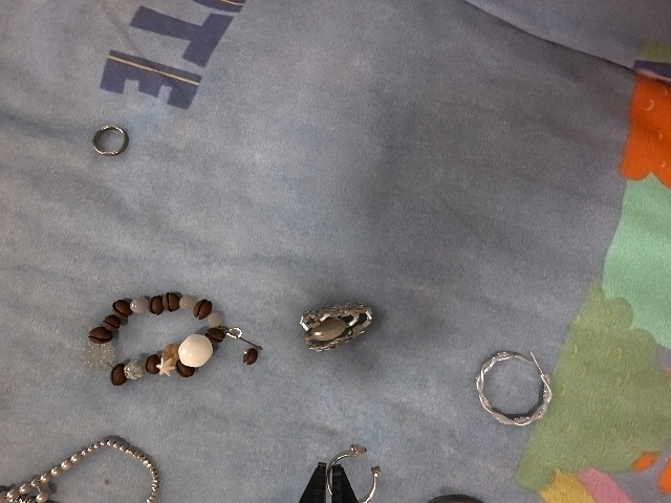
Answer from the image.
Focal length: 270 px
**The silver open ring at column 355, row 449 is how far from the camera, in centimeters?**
10.4 centimeters from the camera.

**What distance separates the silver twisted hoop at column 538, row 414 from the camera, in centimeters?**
Looks like 15.1 centimeters.

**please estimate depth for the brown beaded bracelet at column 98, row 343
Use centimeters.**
Close to 15.5 centimeters.

